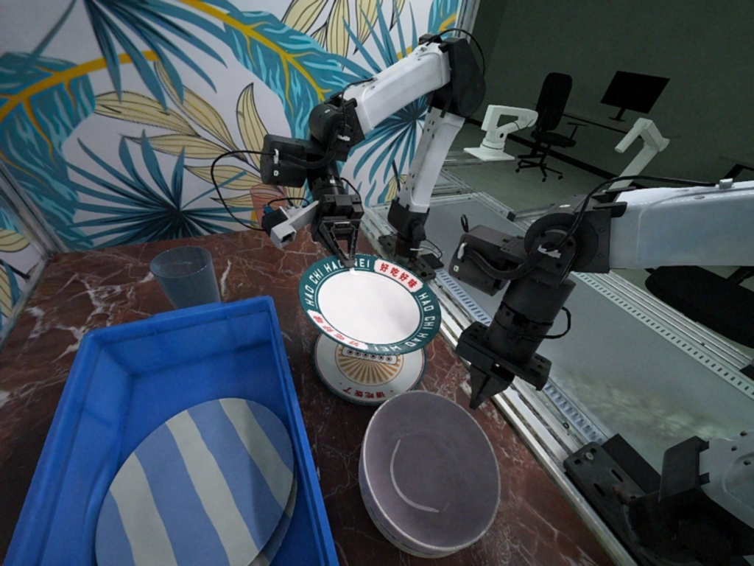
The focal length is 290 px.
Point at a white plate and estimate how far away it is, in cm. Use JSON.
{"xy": [344, 305], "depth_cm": 39.4}
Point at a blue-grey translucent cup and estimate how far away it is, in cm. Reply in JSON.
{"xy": [193, 263], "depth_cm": 49.8}
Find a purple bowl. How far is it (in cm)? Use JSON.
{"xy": [457, 489], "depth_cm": 34.4}
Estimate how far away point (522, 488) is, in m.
0.39
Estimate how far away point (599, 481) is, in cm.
39.0
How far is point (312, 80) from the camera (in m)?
0.68
